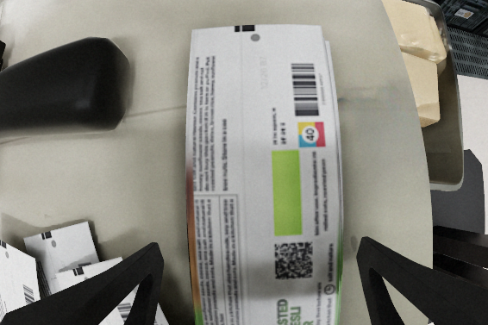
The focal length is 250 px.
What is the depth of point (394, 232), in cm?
13.9
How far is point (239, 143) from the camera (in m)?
0.128
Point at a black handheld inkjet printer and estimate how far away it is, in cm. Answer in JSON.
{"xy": [93, 103], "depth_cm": 10.9}
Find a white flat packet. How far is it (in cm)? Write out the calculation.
Position in the image: (247, 136)
Edges: (187, 202), (338, 196)
Apparent size = sqrt((338 - 187)^2 + (202 - 196)^2) = 151 px
Real size ≈ 7.7 cm
Depth = focal length * real size / apparent size = 250 * 7.7 / 151 = 12.7 cm
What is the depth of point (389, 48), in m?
0.155
